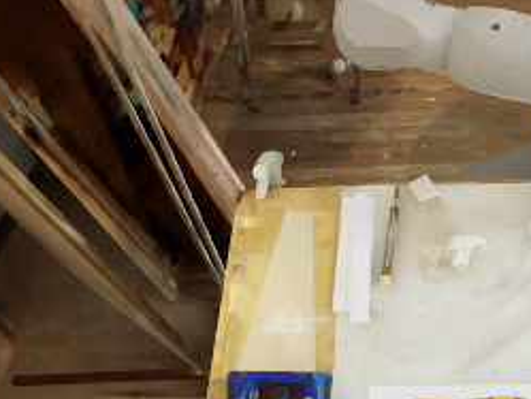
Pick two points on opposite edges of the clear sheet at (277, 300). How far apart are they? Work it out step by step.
Physical size ~ 10.7 cm
Edges: (236, 294), (315, 306)
Size in pixels = sqrt((315 - 236)**2 + (306 - 294)**2) = 80 px
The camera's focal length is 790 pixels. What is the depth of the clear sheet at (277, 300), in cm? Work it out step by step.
Depth = focal length * physical size / size in pixels = 790 * 10.7 / 80 = 105.7 cm
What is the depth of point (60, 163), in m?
1.772
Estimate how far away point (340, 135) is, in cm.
255.8
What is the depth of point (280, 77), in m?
2.789
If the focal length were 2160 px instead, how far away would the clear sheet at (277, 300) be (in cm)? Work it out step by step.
Depth = focal length * physical size / size in pixels = 2160 * 10.7 / 80 = 288.9 cm
